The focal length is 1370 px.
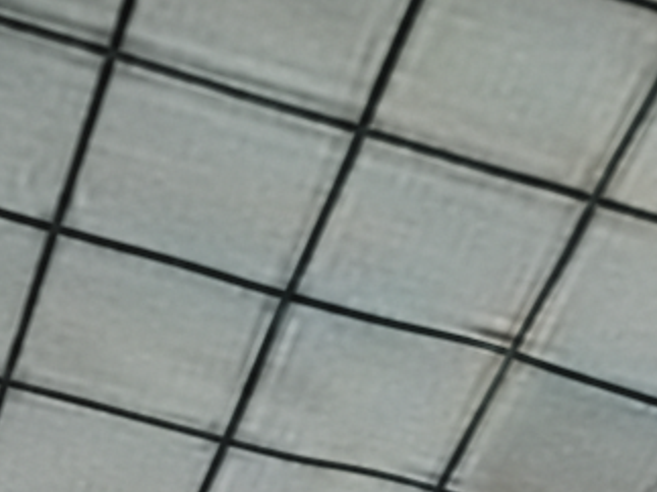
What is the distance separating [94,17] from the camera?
0.234 m

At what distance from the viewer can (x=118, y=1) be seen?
0.233 meters

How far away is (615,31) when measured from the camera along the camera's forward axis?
0.243 meters

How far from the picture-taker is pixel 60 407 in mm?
276

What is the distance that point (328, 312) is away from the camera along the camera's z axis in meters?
0.268

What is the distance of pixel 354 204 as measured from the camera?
0.257 metres

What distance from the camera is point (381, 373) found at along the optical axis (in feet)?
0.908

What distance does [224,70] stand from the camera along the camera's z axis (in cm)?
24.1
